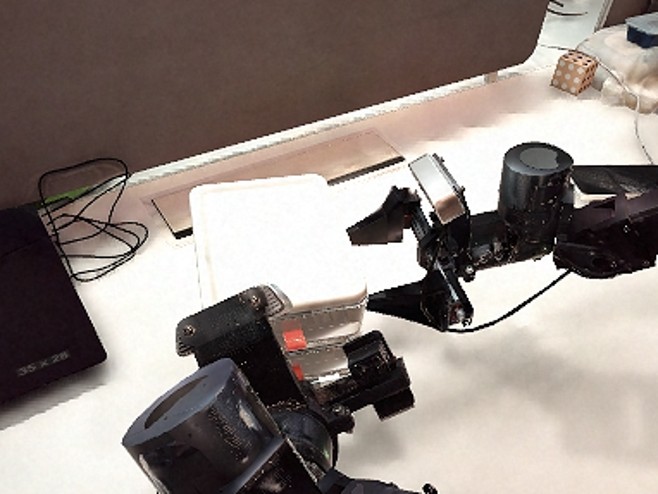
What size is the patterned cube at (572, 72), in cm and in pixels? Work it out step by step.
Actual size ~ 7.7 cm
Edge pixels: (556, 66), (592, 80)
Size in pixels = sqrt((592 - 556)**2 + (80 - 66)**2) = 39 px
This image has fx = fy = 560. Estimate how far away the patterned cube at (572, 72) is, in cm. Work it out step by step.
Distance = focal length * actual size / size in pixels = 560 * 7.7 / 39 = 110.6 cm
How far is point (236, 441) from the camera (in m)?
0.24
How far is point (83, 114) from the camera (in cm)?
68.8
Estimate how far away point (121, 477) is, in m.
0.50
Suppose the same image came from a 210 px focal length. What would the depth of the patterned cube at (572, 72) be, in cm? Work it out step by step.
Distance = focal length * actual size / size in pixels = 210 * 7.7 / 39 = 41.5 cm
